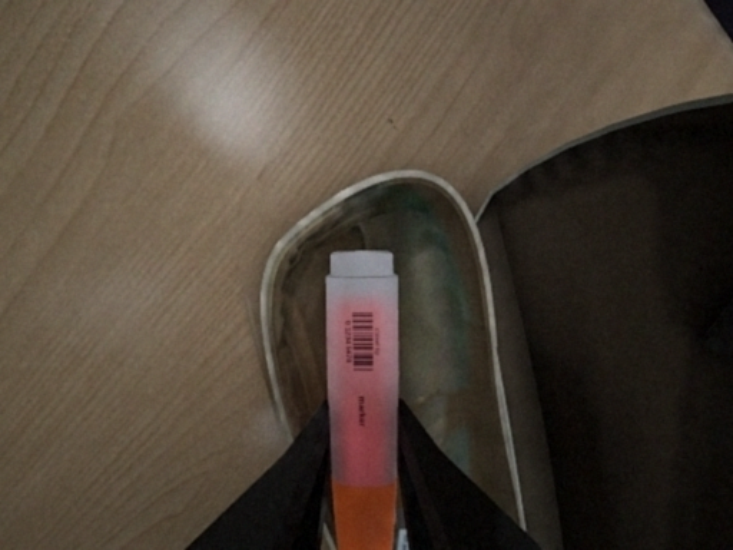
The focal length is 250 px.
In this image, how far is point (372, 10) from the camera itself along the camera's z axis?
116 mm

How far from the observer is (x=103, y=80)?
100 mm

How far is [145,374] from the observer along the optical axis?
110 millimetres

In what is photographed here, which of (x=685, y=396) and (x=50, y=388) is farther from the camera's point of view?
(x=50, y=388)

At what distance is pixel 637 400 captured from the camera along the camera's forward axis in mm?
79

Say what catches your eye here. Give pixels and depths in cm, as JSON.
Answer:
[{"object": "pink highlighter", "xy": [350, 357], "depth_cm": 8.5}]

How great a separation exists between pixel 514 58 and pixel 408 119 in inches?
2.66

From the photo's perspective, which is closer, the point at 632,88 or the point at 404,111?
the point at 404,111

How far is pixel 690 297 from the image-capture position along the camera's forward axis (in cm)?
6.3

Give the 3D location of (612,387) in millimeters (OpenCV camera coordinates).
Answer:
(85, 39, 86)

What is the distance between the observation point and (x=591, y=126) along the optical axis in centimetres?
14.1

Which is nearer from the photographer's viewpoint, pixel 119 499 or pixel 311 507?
pixel 311 507

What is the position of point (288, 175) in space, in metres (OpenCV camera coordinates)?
(-0.036, -0.046, 0.115)

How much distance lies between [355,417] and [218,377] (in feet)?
0.23

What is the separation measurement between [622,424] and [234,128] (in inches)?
7.37

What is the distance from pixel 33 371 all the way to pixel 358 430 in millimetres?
136

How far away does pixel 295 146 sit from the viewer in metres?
0.11

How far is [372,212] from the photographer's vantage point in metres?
0.11
